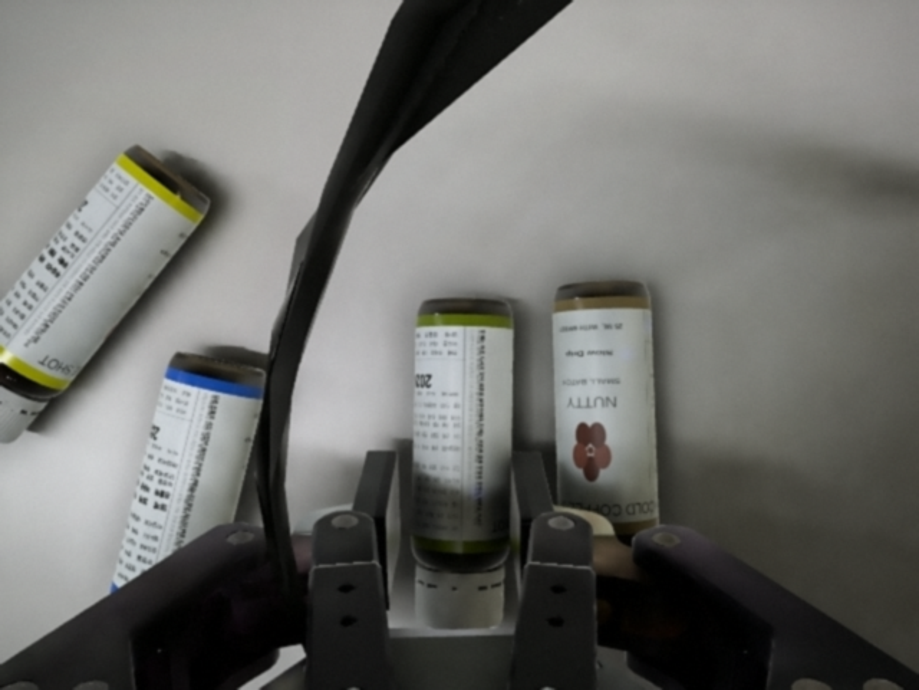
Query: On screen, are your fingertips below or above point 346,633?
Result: Above.
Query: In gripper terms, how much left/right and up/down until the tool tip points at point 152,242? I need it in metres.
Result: Left: 0.073m; up: 0.060m.
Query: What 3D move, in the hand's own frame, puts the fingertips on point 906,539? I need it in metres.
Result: Right: 0.118m; down: 0.017m; forward: 0.006m.
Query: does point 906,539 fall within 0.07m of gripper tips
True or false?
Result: False.
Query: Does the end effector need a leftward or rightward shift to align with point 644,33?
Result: Right.
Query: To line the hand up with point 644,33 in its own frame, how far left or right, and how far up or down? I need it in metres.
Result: Right: 0.050m; up: 0.111m.
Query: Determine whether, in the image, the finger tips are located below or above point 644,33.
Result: Below.
